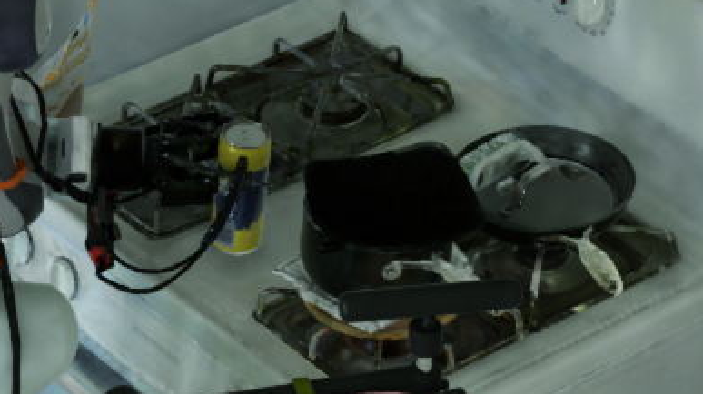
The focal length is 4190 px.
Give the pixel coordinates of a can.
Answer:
(249, 146)

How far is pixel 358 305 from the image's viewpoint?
3959 mm

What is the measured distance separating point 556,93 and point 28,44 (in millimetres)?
956

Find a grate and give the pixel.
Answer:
[653,231]

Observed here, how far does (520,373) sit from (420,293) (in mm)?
514

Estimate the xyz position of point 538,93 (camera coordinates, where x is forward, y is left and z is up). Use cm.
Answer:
(487.5, -21.8, 12.0)

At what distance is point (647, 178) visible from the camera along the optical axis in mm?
4749

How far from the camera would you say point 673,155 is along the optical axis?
15.465ft

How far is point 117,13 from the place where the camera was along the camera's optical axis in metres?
4.939

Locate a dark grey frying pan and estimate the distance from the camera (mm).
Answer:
(558, 142), 4718 mm

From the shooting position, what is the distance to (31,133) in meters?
4.455

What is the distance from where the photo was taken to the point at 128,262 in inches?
182.88

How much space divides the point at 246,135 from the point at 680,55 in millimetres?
485

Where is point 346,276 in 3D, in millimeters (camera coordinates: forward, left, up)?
(4449, 6, -85)

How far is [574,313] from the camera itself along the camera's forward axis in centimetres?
456.3

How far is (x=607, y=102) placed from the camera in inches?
188.20
